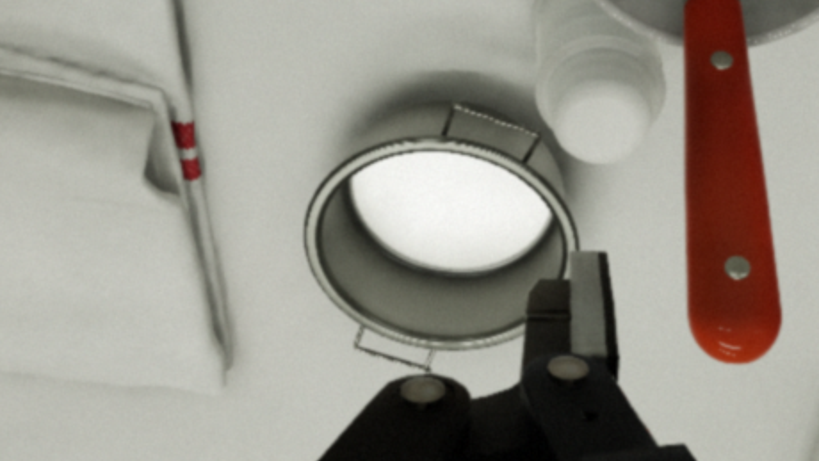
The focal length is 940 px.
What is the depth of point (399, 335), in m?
0.364
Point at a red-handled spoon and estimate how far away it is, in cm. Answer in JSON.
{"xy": [734, 278], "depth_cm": 18.0}
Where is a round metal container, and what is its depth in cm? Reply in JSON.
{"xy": [401, 239], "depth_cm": 38.4}
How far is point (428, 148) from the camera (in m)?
0.313
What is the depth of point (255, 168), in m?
0.369
